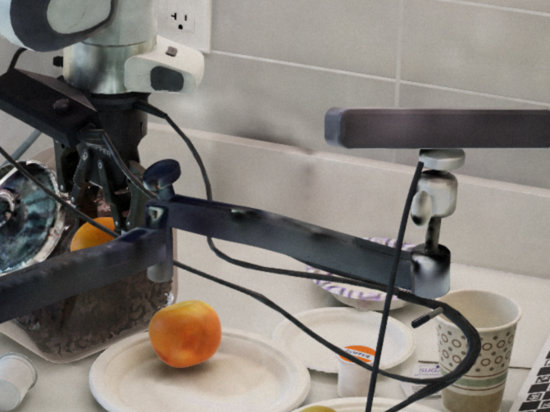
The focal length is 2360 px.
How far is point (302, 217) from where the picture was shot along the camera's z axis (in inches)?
107.45

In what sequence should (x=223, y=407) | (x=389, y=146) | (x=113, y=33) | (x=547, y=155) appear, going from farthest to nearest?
(x=547, y=155)
(x=223, y=407)
(x=113, y=33)
(x=389, y=146)

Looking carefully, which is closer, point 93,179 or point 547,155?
point 93,179

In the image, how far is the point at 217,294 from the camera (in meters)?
2.60

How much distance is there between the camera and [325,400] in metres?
2.34

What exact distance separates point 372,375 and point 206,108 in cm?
105.8

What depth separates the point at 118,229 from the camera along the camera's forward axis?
2.22 m

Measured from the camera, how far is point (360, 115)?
1.69m

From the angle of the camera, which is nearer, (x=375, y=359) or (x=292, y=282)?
(x=375, y=359)

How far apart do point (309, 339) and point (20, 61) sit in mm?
552

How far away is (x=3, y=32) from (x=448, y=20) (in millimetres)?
667

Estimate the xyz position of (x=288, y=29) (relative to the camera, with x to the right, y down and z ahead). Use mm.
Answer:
(15, -200, 2664)

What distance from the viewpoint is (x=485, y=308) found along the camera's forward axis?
237.1 centimetres

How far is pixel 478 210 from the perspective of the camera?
8.684 ft

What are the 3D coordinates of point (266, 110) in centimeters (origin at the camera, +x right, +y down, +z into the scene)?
(-0.9, -10.9, 271.3)

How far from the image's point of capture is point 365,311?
8.319 feet

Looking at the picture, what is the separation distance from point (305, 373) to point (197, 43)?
0.49m
